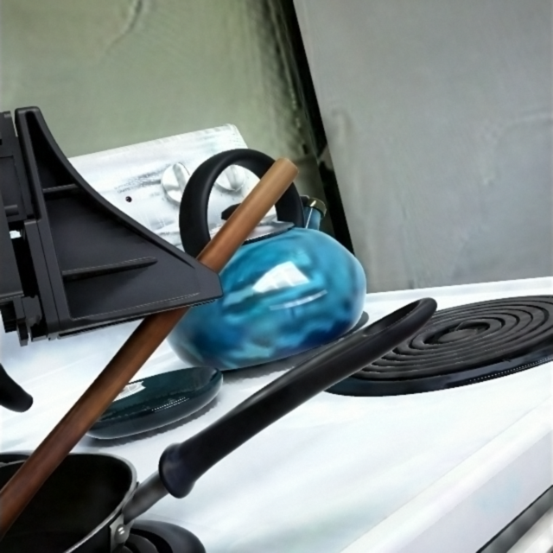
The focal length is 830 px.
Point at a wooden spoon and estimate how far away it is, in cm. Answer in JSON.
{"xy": [118, 372], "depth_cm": 38.6}
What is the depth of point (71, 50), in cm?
109.2
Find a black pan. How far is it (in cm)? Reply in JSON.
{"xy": [79, 520], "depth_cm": 45.4}
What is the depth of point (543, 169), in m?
1.019
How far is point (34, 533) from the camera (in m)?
0.460
